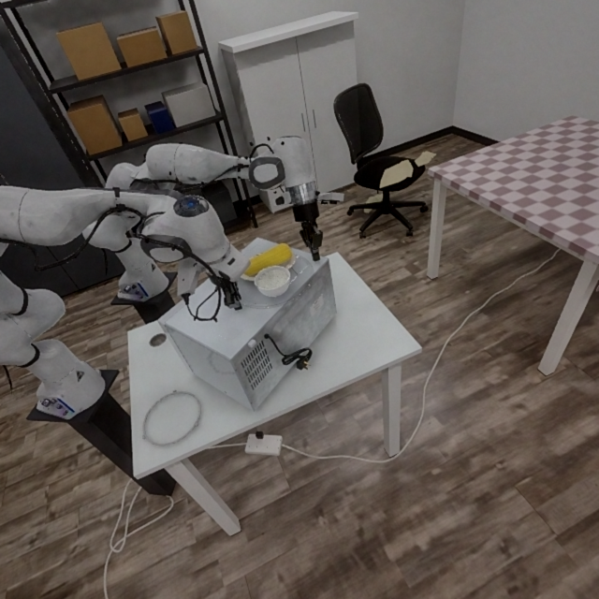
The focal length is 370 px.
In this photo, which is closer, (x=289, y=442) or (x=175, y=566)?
(x=175, y=566)

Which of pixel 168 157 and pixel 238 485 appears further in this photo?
pixel 238 485

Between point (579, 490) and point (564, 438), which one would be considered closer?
point (579, 490)

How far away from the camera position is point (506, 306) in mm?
2198

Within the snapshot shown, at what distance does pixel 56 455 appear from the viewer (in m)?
1.978

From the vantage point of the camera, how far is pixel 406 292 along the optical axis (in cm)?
242.5

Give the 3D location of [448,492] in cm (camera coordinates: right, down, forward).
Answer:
(61.4, 79.4, 153.3)

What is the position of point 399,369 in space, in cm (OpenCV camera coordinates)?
(33.5, 23.4, 125.3)

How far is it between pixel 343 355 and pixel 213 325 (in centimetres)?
42.5

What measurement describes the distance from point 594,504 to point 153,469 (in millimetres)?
1606

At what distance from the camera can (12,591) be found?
154.1cm

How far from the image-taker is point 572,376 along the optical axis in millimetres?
1810

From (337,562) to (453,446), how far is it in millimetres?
685

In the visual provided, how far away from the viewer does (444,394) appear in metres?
1.856

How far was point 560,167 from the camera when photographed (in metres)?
1.806

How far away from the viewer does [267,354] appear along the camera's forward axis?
1032mm

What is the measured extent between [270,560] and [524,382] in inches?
55.61

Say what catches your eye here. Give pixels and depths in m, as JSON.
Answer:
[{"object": "white bowl", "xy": [271, 293], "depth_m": 0.999}]
